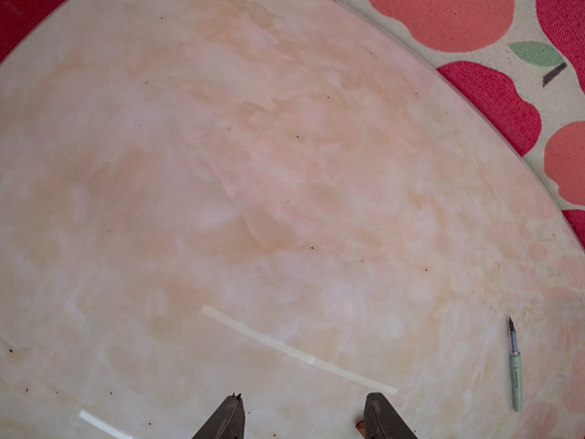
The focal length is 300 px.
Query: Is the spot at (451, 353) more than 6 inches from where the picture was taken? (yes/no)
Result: yes
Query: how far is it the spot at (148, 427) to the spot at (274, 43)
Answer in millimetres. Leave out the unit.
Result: 292
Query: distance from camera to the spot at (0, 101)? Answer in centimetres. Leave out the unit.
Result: 13.8
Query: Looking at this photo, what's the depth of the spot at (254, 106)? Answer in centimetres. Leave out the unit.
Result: 20.1
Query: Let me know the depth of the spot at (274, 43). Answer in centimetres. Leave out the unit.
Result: 21.9
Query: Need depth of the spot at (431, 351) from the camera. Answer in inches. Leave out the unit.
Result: 8.1
